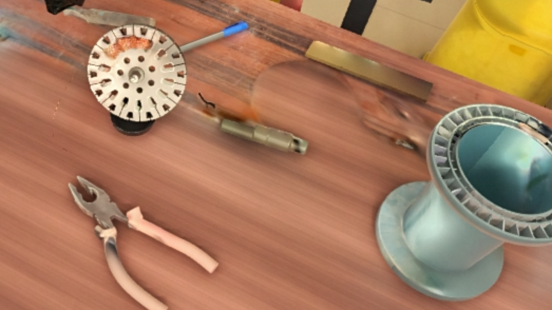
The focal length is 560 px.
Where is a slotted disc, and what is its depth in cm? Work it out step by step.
Pixel: (124, 45)
Endpoints: (116, 114), (159, 28)
Apparent size = √((159 - 116)² + (114 - 28)²) = 96 px
Physical size ≈ 13.0 cm
Distance from the camera = focal length · physical size / apparent size = 560 · 13.0 / 96 = 75.8 cm
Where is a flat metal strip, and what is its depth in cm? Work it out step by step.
Pixel: (353, 66)
Endpoints: (309, 47), (429, 93)
Apparent size = √((429 - 309)² + (93 - 47)²) = 129 px
Physical size ≈ 18.6 cm
Distance from the camera = focal length · physical size / apparent size = 560 · 18.6 / 129 = 80.7 cm
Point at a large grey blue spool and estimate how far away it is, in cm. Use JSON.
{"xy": [436, 230], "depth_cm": 60.7}
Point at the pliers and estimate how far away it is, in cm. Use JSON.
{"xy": [134, 216], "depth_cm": 66.0}
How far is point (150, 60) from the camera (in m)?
0.714
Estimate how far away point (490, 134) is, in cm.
59.1
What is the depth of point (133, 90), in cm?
73.0
